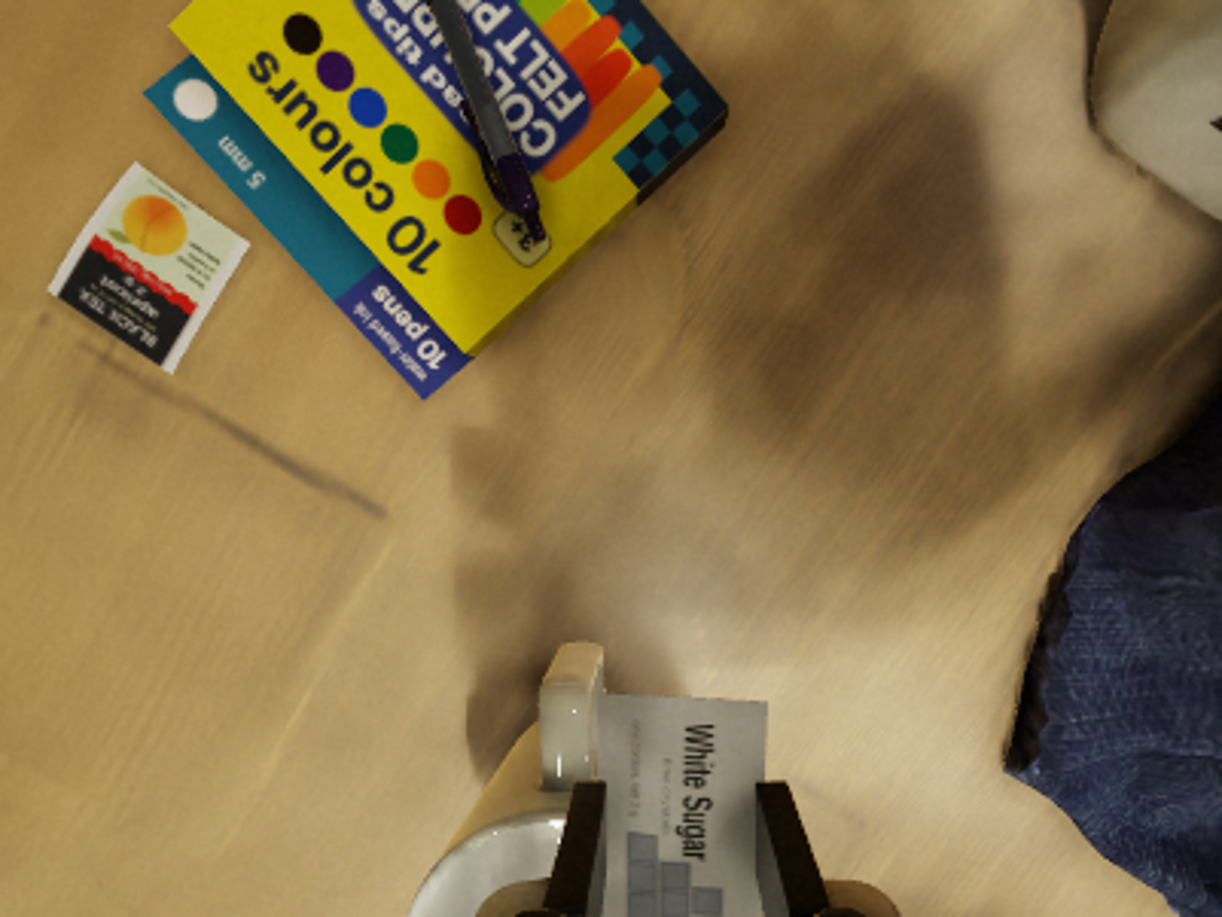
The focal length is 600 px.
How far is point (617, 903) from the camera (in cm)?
13.3
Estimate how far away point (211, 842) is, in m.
0.261
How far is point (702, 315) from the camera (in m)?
0.247
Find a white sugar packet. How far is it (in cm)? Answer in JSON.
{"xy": [662, 894], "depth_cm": 13.2}
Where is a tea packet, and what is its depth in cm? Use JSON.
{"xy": [153, 306], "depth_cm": 24.0}
